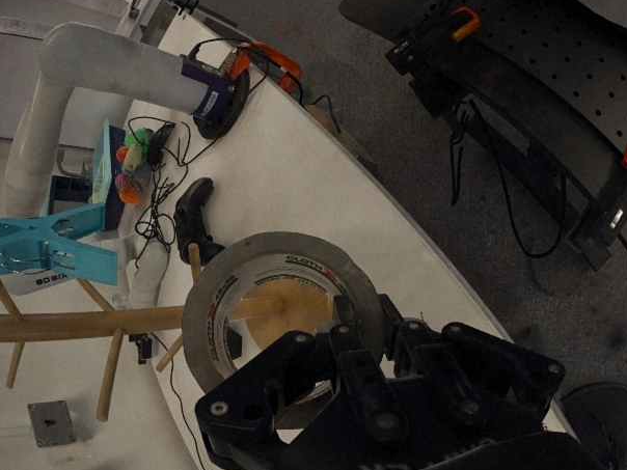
1. Estimate the camera's range to the gray tape at 234,264. A rough figure will do. Tell me briefly.
Roughly 15 centimetres from the viewpoint.
2. Please report the distance between the lens and the wooden holder at 115,323. A rough figure will do. Tell me briefly.
The camera is 21 centimetres from the wooden holder at 115,323.
3. 6 centimetres: is the blue peg at 14,244 farther than that from the camera? True or false?
True.
4. Give the depth of the surface at 409,223 relative to the camera. A rough figure will do. Tell me briefly.
Close to 29 centimetres.
5. Taking depth into account, what's the distance between the wooden holder at 115,323 and the surface at 364,447? A rough figure will do. Tell me briefly.
About 23 centimetres apart.
